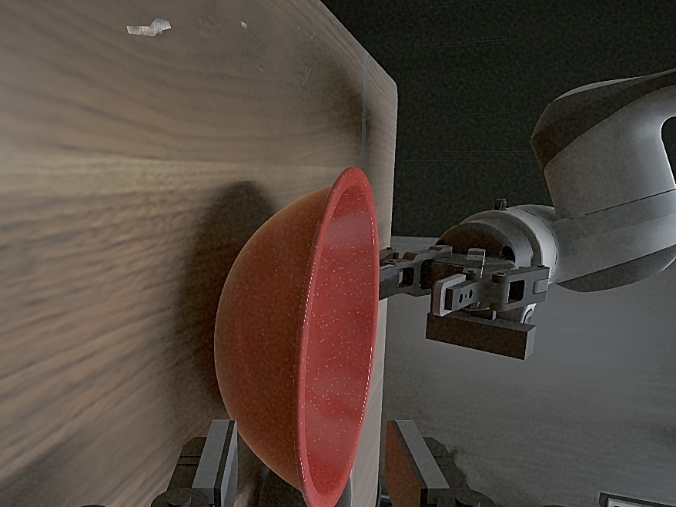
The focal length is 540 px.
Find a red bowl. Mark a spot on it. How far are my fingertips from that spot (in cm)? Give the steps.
Where the fingertips would meet: pixel (312, 457), depth: about 15.7 cm
Red bowl: pixel (262, 349), depth: about 20.5 cm
Forward = object depth - fingertip depth = 20.5 - 15.7 = 4.8 cm
Right of the fingertips: about -1.6 cm
Down from the fingertips: about -2.6 cm
Distance = sqrt(forward^2 + right^2 + down^2) = sqrt(4.8^2 + (-1.6)^2 + (-2.6)^2) = 5.7 cm
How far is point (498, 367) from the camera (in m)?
1.819
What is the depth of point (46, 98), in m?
0.143
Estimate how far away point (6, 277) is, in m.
0.135
